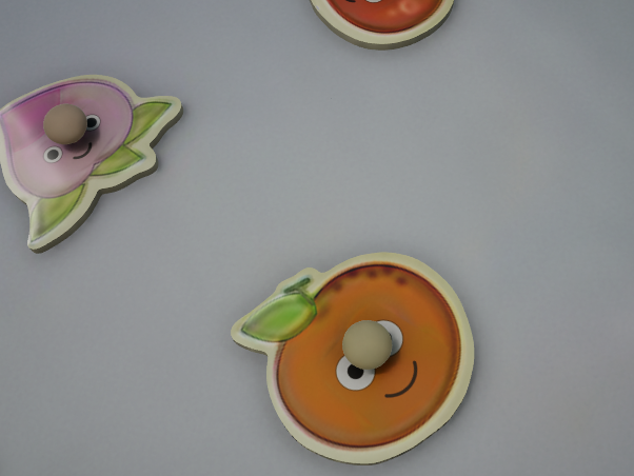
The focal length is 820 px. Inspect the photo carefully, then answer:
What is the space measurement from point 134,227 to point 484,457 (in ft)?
0.383

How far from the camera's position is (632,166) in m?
0.239

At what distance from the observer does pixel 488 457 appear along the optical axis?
8.20 inches

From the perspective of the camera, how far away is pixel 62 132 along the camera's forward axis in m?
0.240

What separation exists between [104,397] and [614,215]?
15.0 cm

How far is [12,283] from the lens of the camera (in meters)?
0.236

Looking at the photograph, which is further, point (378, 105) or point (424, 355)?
point (378, 105)

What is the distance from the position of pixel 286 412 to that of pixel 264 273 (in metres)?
0.041

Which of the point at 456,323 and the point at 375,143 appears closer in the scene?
the point at 456,323

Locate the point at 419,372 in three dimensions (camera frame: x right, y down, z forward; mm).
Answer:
(27, 35, 215)

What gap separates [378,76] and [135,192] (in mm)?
83

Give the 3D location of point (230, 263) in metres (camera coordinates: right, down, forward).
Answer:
(-0.025, 0.007, 0.234)

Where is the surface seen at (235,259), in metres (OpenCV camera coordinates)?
(-0.023, 0.006, 0.235)

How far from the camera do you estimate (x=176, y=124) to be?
0.835 ft

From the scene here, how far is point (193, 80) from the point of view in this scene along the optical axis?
0.261 m

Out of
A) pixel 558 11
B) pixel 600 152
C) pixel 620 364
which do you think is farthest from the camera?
pixel 558 11

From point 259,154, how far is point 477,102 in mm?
68

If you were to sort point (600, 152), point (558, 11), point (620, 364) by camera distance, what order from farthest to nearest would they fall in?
point (558, 11), point (600, 152), point (620, 364)

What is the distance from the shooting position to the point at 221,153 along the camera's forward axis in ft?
0.818

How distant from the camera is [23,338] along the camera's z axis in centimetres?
22.9

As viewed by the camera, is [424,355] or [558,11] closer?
[424,355]

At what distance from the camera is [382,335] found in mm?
208
